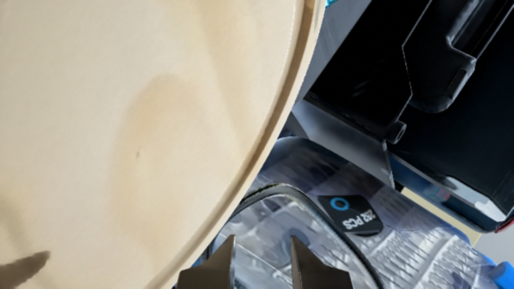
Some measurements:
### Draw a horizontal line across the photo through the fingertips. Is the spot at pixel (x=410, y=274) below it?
Yes

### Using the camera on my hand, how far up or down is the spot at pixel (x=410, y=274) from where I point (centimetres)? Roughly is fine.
Down: 21 centimeters

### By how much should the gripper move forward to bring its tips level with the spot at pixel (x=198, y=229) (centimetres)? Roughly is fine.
Approx. 7 centimeters

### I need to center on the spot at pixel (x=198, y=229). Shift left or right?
Left

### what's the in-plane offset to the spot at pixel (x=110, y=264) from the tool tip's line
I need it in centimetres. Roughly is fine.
Left: 5 centimeters; down: 2 centimeters

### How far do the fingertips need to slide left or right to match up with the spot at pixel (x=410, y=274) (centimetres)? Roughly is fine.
Right: 14 centimeters

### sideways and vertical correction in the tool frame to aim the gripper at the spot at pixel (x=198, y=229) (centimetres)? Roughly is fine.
Left: 3 centimeters; down: 3 centimeters

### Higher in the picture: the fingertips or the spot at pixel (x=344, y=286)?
The fingertips

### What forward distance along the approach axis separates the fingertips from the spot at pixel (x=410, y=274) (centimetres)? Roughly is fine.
Approx. 33 centimeters

